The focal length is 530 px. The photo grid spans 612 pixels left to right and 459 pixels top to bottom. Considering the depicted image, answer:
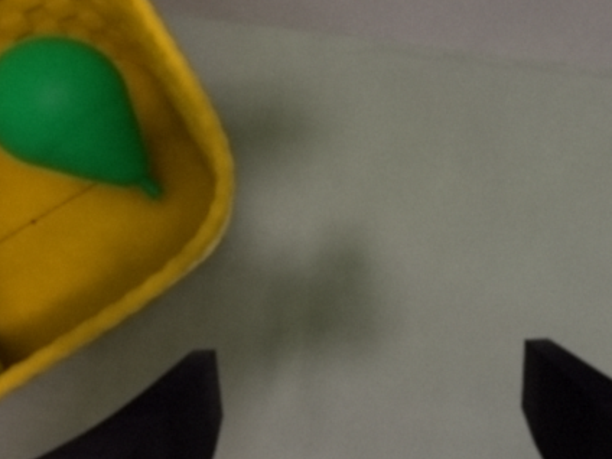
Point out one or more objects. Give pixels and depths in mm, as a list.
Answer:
- green pear [28, 94]: 236 mm

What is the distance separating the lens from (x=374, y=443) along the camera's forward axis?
272 millimetres

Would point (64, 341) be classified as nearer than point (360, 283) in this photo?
Yes

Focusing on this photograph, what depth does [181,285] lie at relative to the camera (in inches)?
11.40

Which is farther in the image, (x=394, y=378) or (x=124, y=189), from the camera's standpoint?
(x=124, y=189)

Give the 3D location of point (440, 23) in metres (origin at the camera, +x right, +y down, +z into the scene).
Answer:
(0.074, -0.111, 0.276)

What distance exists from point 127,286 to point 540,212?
0.225m

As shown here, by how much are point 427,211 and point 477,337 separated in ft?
0.230

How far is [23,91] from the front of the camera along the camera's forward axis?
0.235m

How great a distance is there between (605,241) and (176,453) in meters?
0.253

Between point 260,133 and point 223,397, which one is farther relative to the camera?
point 260,133

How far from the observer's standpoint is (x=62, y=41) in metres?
0.248

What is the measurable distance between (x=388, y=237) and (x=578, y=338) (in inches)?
4.34

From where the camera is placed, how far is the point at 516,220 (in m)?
0.284

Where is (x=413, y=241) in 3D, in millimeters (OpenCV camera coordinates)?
(59, 6, 286)

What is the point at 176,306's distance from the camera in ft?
0.945

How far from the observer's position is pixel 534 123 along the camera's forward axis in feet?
0.957

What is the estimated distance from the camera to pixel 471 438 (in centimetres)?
26.9
